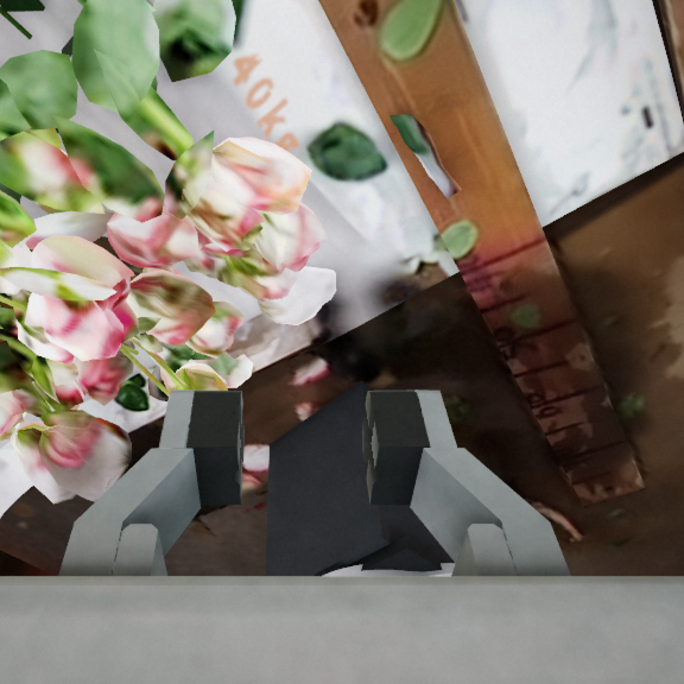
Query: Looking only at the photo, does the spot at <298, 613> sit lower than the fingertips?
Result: Yes
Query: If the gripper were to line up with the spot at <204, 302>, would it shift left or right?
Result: Left
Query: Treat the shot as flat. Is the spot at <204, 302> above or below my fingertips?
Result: Above
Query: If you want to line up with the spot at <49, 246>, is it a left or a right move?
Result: Left
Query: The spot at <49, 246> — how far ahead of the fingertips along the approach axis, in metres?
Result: 0.235 m
